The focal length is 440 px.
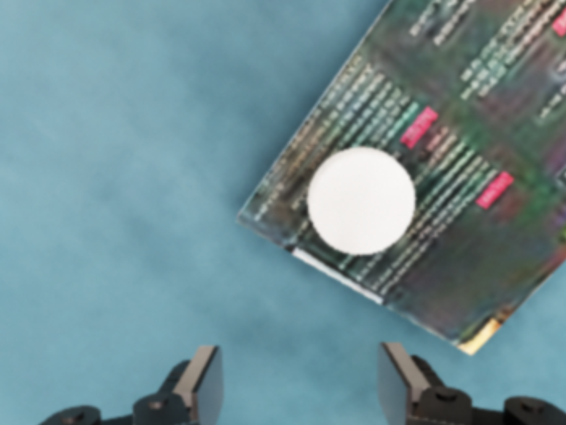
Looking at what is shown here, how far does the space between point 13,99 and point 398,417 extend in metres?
0.175

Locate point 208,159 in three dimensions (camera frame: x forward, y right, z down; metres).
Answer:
(0.178, -0.029, -0.019)

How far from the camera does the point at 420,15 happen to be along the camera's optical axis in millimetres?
154

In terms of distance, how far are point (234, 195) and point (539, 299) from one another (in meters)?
0.142

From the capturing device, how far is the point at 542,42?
15.6cm

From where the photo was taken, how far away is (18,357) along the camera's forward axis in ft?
0.656

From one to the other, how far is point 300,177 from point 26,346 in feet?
0.483

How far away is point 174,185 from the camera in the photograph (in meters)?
0.181

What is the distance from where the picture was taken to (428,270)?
0.574 ft

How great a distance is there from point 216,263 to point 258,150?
0.051 m

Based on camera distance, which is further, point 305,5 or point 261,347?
point 261,347

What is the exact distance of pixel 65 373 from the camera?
20.2 cm

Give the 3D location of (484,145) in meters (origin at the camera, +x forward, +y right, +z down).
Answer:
(0.164, 0.074, -0.023)

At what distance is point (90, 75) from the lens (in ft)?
0.564

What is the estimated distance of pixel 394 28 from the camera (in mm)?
155
